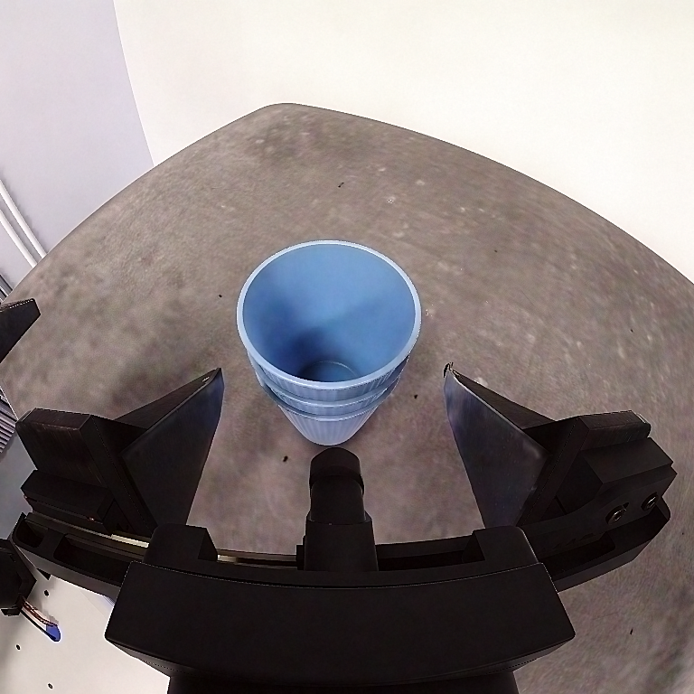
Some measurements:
- Quick one: depth of the blue cup at (335, 314)? Roughly is fine. Answer in a sentence.
- The camera sees the blue cup at (335, 314) at a depth of 21 centimetres.
- Taking depth into account, what's the distance between the blue cup at (335, 314) and pixel (649, 324)? Roughly is fine. Answer in a sentence.
- Between the blue cup at (335, 314) and pixel (649, 324), the distance is 47 centimetres.
- Of pixel (605, 587) and pixel (627, 212), which is a longer way from the camera? Answer in a sentence.
- Measured from the camera, the farther of pixel (605, 587) and pixel (627, 212) is pixel (627, 212).
- Tell me the distance from the camera to pixel (367, 305). Roughly is fine. Answer in a sentence.
- In this image, the depth of pixel (367, 305) is roughly 20 centimetres.
- What distance separates pixel (649, 324) from the camera? Roughly is fine. Answer in a sentence.
- Looking through the camera, pixel (649, 324) is about 35 centimetres away.
- I'd like to know the distance between pixel (491, 249) and pixel (627, 212). Roughly is fine. Answer in a sentence.
- Measured point to point, pixel (491, 249) and pixel (627, 212) are 37 centimetres apart.
- Tell me the distance from the viewpoint to pixel (426, 426). Roughly is fine. Answer in a sentence.
- Pixel (426, 426) sits 27 centimetres from the camera.
